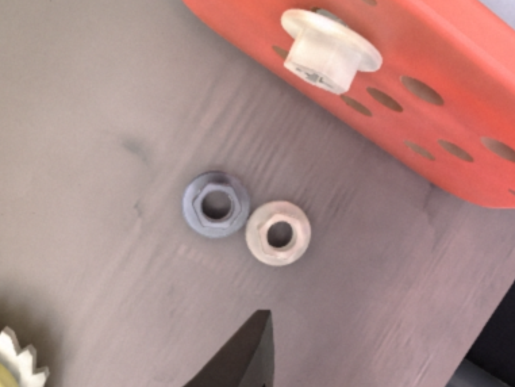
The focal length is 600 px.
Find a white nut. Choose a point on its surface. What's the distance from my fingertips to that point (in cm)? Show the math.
Where the fingertips would meet: at (405, 333), depth ≈ 12.2 cm
White nut: at (300, 238), depth ≈ 29.0 cm
Ahead = object depth − fingertip depth = 29.0 − 12.2 = 16.8 cm
Right of the fingertips ≈ -3.2 cm
Down from the fingertips ≈ -1.5 cm
Total distance = √(ahead² + right² + down²) = √(16.8² + (-3.2)² + (-1.5)²) = 17.2 cm
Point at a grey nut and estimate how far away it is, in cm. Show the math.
Position in the image: (199, 217)
Edge pixels: (181, 204), (250, 204)
Size in pixels = 250 − 181 = 69 px
True size ≈ 3.2 cm
Distance from the camera = focal length × true size / size in pixels = 600 × 3.2 / 69 = 27.8 cm
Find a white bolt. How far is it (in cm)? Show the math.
Position in the image: (325, 49)
Edge pixels: (281, 21), (355, 73)
Size in pixels = √((355 − 281)² + (73 − 21)²) = 90 px
True size ≈ 2.7 cm
Distance from the camera = focal length × true size / size in pixels = 600 × 2.7 / 90 = 18.0 cm
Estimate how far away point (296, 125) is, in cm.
29.7
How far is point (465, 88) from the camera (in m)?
0.166
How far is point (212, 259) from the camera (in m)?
0.294
